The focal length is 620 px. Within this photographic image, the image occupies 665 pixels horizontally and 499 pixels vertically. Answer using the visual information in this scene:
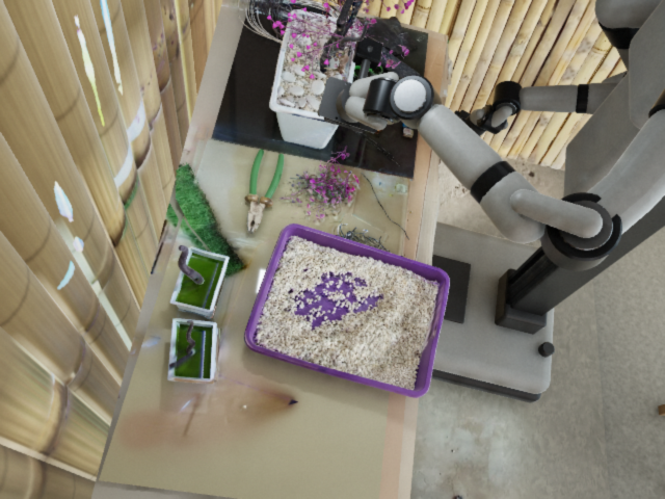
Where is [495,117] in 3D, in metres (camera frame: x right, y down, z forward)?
(0.376, -0.304, 1.427)

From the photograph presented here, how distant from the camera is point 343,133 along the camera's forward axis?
4.175 ft

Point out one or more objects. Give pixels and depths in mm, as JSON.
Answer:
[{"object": "purple gravel tray", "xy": [346, 292], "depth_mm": 1120}, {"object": "artificial purple flower tree", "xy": [341, 20], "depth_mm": 1031}, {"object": "green artificial grass strip", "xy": [193, 205], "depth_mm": 1155}, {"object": "green handled pliers", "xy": [250, 199], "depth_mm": 1159}, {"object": "small white planter", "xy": [208, 272], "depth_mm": 1065}]

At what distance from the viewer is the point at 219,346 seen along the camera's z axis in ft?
3.456

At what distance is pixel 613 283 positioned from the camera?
2176 millimetres

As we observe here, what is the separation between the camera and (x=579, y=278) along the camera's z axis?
153.6cm

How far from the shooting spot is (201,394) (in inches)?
39.99

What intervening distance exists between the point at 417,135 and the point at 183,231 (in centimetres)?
52.2

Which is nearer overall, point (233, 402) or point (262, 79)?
point (233, 402)

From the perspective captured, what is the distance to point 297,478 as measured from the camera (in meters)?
0.981

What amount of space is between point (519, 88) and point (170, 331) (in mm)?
934

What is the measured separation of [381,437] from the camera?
3.367 feet

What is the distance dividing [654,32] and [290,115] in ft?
2.019

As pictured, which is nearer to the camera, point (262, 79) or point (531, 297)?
point (262, 79)

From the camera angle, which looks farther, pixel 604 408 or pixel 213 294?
pixel 604 408

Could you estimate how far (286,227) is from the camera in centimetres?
111.1

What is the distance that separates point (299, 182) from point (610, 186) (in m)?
0.590

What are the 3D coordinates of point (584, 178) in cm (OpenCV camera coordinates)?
(47.4, -13.4, 116.2)
